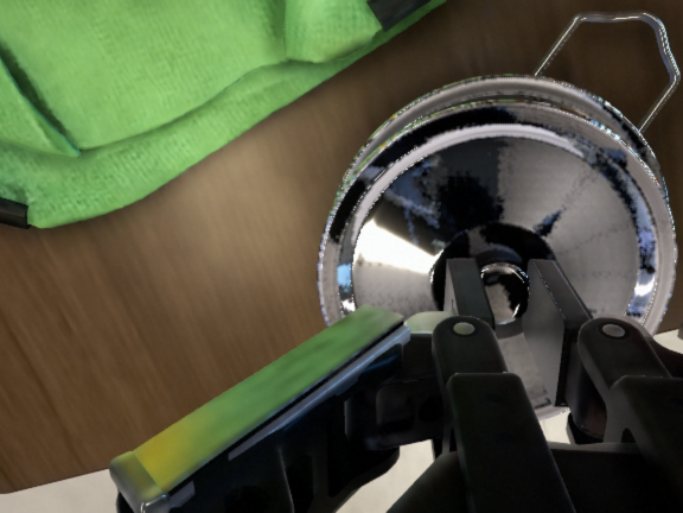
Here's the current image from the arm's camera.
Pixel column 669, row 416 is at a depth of 88 mm.
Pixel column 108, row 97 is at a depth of 198 mm.
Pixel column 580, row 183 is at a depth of 162 mm.
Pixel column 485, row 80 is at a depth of 164 mm.
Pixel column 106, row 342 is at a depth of 243 mm.
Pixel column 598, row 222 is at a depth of 165 mm.
